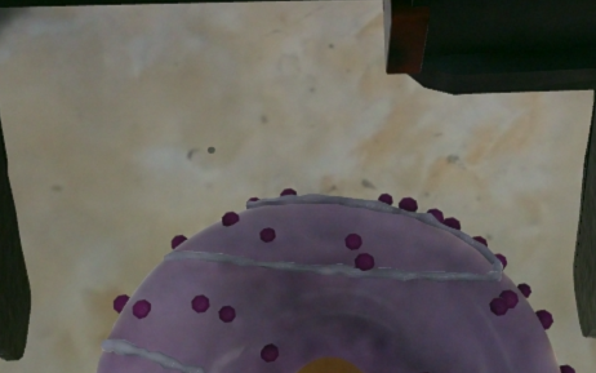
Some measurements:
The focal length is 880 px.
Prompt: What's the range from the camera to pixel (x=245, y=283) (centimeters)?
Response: 11.9cm

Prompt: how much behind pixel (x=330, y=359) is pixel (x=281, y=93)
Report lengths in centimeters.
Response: 17.3cm

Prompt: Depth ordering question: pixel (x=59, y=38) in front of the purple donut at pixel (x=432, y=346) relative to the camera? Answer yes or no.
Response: No

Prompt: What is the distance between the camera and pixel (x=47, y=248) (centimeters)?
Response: 27.4cm

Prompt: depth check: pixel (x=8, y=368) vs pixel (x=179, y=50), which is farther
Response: Pixel (x=179, y=50)

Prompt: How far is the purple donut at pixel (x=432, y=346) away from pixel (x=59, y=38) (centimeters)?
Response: 22.8cm

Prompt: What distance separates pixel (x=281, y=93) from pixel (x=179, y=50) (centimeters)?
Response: 3.9cm

